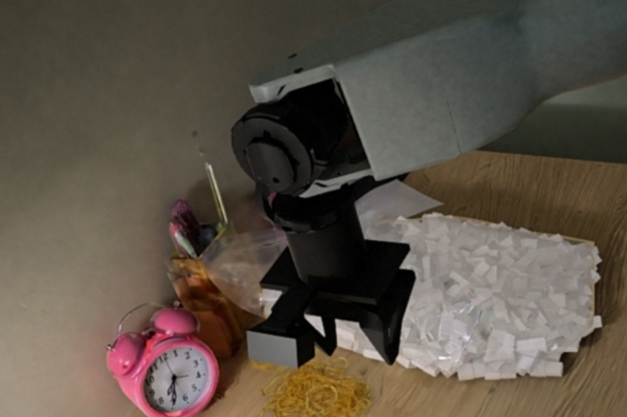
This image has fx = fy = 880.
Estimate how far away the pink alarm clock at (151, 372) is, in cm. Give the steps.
True size: about 9.2 cm
Endpoints: (123, 392), (198, 339)
Size in pixels = sqrt((198 - 123)^2 + (392 - 339)^2) = 92 px
Depth = focal length * true size / size in pixels = 880 * 9.2 / 92 = 88.0 cm
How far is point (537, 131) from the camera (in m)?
1.379
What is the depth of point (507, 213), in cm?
101.3
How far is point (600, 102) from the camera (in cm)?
128.8
